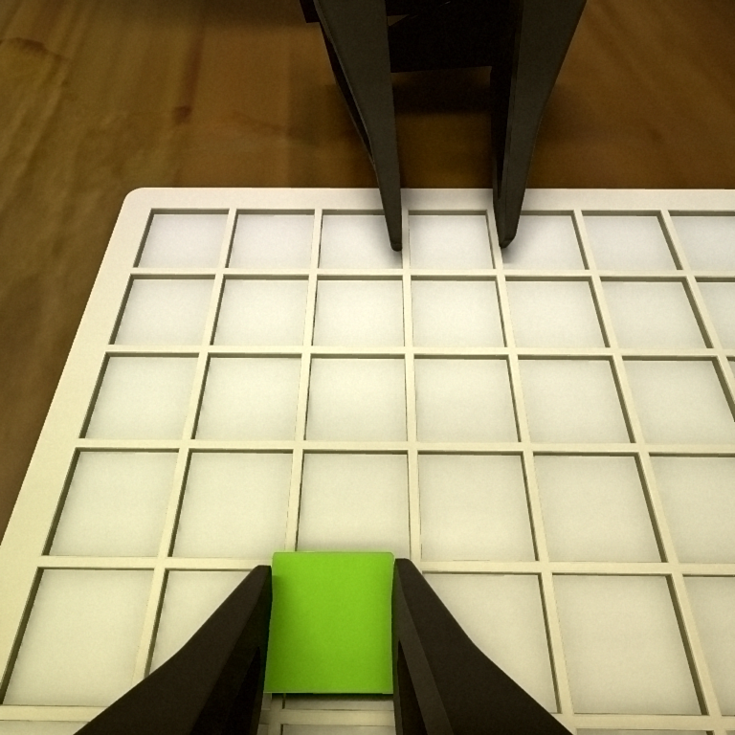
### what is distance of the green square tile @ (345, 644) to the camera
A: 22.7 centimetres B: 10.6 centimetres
B

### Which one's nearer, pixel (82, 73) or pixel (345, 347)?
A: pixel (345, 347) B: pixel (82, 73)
A

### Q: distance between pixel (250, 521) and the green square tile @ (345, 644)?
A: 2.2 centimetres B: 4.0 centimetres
B

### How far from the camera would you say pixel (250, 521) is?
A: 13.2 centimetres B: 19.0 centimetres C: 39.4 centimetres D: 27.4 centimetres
A

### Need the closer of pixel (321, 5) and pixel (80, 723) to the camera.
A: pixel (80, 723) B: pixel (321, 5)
A

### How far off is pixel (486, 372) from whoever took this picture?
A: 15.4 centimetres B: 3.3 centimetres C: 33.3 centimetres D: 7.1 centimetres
A

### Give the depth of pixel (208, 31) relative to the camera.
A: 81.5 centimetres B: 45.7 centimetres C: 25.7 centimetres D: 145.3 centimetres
C

